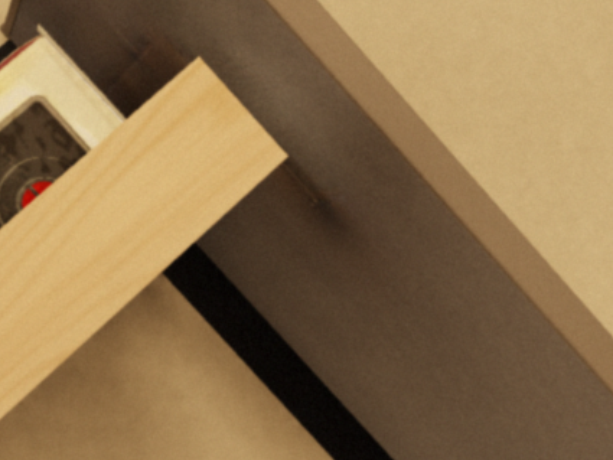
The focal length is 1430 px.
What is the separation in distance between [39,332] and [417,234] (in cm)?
62.9

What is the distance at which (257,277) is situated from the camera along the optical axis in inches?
89.69

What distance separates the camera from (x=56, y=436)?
2315 millimetres

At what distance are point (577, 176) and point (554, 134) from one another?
0.284 ft

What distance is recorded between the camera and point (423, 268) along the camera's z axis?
1740mm

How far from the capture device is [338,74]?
1541mm

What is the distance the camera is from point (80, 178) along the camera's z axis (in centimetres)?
118.0

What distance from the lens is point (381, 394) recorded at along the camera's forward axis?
2.227 metres

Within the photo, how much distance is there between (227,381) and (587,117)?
81.9 centimetres

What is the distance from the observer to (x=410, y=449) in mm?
2320

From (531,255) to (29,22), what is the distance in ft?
3.277

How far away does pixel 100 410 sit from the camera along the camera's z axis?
2336 mm

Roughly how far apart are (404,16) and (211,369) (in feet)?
2.337

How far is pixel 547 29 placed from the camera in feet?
8.534

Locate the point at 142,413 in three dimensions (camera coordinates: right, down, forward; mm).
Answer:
(-270, 301, 2351)

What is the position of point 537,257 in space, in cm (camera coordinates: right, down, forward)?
(25.5, 3.0, 157.2)

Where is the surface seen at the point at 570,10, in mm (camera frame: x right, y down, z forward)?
(484, -402, 2616)
